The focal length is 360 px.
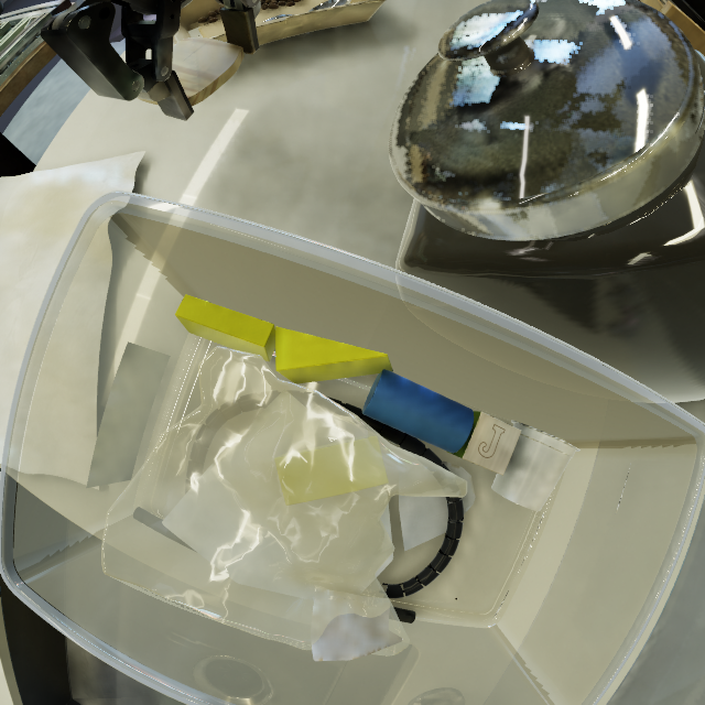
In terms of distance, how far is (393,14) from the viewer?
11.17 inches

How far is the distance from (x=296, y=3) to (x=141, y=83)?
333 millimetres

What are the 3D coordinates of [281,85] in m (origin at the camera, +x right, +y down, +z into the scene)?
(-0.064, -0.242, 0.256)

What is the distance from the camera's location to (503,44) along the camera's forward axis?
0.219 ft

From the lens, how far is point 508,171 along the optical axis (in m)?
0.08

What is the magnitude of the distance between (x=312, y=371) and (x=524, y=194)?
140 millimetres

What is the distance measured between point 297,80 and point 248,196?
137 millimetres

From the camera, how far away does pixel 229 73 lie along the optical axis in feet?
0.54

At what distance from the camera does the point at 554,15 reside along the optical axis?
0.07m

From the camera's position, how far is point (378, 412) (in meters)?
0.19

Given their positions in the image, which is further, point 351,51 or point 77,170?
point 351,51

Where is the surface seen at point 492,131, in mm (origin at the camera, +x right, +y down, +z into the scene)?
(42, -66, 87)

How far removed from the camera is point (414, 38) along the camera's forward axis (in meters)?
0.28

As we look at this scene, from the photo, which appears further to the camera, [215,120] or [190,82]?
[215,120]

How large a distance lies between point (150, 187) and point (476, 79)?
9.93 inches

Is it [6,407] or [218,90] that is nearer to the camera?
[6,407]

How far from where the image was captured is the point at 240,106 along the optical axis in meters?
0.25
